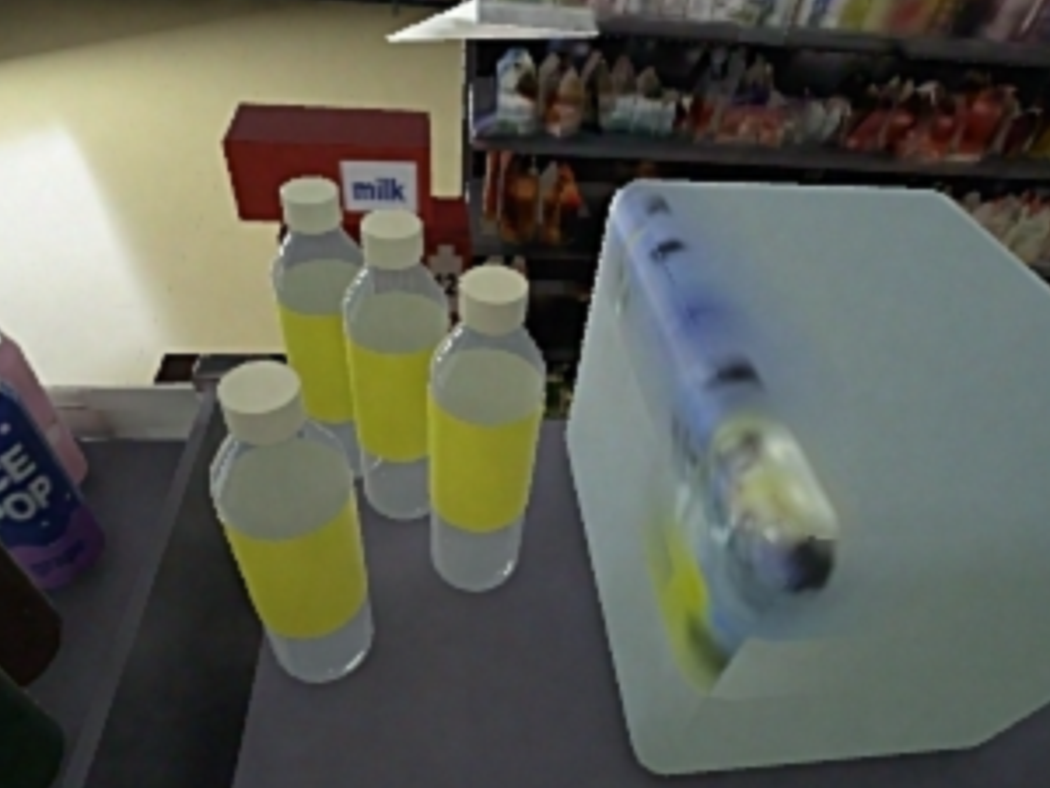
Operator: Which is closer to where the photo was taken from, the water bottle seen at (309, 607) or the pale green pack seen at (806, 534)?
Robot: the pale green pack
Operator: check: width of the water bottle seen at (309, 607) < 0.2m?
Robot: yes
Operator: Based on this photo, what's the distance between the pale green pack seen at (806, 534) and the water bottle seen at (309, 607)?
Robot: 0.261m
